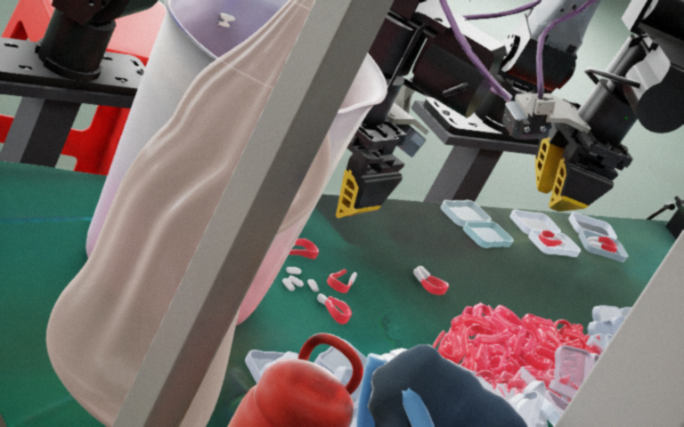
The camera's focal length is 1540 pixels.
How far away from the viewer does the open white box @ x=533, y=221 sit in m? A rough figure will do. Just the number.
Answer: 1.8
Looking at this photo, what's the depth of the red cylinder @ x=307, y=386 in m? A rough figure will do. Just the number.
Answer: 0.9
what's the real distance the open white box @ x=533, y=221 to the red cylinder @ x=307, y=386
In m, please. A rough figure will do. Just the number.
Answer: 0.9
